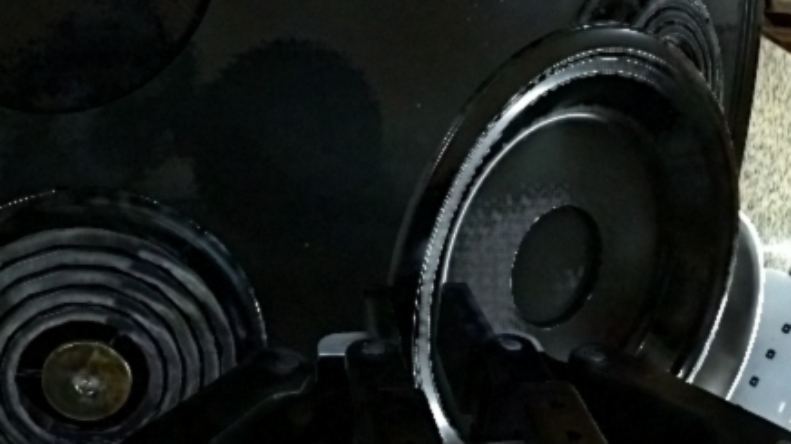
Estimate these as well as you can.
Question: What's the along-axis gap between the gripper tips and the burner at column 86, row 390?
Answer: 4.7 inches

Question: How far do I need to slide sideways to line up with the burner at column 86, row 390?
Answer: 6.5 inches to the left

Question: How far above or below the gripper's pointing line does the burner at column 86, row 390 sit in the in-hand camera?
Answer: 4.2 inches down

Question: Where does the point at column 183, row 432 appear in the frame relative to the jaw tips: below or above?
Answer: below

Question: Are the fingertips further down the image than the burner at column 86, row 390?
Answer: no

